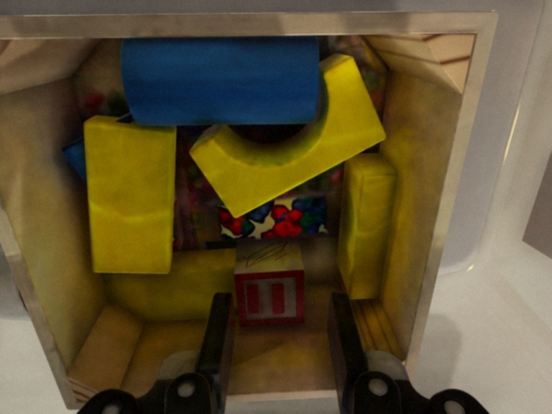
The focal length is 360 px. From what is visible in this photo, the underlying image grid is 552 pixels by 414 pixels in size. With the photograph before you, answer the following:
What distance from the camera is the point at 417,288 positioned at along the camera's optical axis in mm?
120

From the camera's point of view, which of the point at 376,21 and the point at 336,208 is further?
the point at 336,208

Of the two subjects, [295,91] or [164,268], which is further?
[164,268]

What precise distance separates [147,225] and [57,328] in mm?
45

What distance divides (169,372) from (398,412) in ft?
0.21

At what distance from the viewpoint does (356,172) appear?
143mm

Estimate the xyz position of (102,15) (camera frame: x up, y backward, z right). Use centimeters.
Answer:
(4.2, -8.0, -3.8)

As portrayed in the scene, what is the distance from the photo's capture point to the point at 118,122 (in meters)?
0.12

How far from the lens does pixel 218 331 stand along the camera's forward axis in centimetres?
11.8

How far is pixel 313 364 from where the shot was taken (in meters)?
0.15

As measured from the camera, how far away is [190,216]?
16.3cm

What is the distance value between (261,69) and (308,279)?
11.6cm

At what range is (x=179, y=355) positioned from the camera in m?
0.11

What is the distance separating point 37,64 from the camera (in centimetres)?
10.2

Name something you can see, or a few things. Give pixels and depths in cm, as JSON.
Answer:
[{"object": "yellow arch", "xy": [241, 181], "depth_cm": 12.5}, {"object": "cube", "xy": [265, 279], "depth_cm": 15.4}, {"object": "yellow block", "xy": [145, 242], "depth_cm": 14.0}]

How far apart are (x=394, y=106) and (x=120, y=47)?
10.4 centimetres

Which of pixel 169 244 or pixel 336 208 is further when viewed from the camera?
pixel 336 208

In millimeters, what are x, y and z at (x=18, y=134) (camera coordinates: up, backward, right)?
(21, -105, -75)
